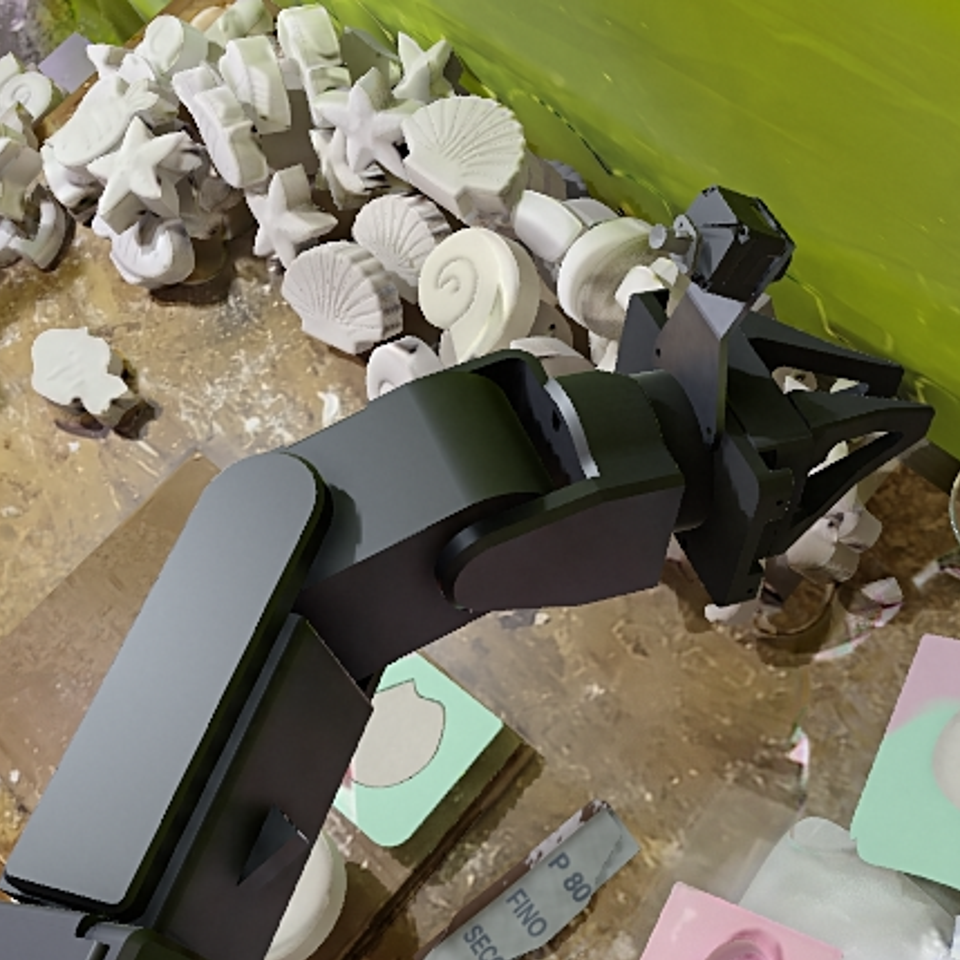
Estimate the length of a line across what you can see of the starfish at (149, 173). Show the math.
Physical size ≈ 6.9 cm
Opposite edges: (104, 221), (187, 134)
Size in pixels = sqrt((187 - 104)^2 + (221 - 134)^2) = 120 px
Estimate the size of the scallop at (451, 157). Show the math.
Physical size ≈ 6.7 cm
Opposite edges: (402, 163), (527, 150)
Size in pixels = sqrt((527 - 402)^2 + (163 - 150)^2) = 126 px
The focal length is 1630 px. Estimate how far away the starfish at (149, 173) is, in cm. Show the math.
Distance = focal length * physical size / size in pixels = 1630 * 6.9 / 120 = 93.7 cm
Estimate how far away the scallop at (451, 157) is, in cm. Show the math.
Distance = focal length * physical size / size in pixels = 1630 * 6.7 / 126 = 86.7 cm
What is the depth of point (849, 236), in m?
0.734
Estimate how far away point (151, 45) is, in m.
1.024
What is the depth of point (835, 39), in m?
0.541
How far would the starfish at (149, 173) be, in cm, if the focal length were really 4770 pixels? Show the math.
Distance = focal length * physical size / size in pixels = 4770 * 6.9 / 120 = 274.3 cm
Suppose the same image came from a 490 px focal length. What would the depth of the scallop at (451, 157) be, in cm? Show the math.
Distance = focal length * physical size / size in pixels = 490 * 6.7 / 126 = 26.1 cm
